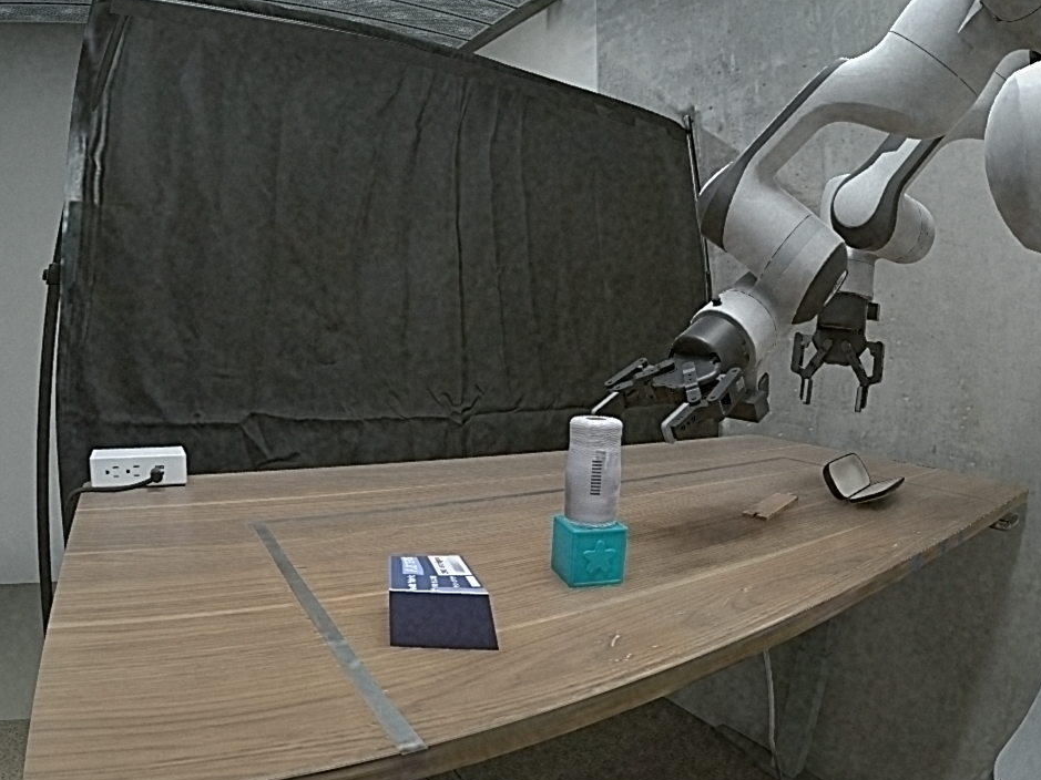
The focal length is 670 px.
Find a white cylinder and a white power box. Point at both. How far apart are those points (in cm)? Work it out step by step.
White cylinder: pixel (583, 490), depth ≈ 58.3 cm
White power box: pixel (128, 468), depth ≈ 82.0 cm
Offset in the image plane ≈ 58.6 cm
Depth offset = 82.0 − 58.3 = 23.7 cm
Distance = √(offset in the image plane² + depth offset²) = √(58.6² + 23.7²) = 63.2 cm
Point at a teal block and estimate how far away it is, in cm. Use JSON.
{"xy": [606, 556], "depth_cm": 58.6}
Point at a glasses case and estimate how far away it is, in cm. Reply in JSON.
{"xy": [839, 470], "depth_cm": 98.5}
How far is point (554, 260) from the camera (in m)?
1.43
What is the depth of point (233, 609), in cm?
49.1
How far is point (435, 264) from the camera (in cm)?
127.1
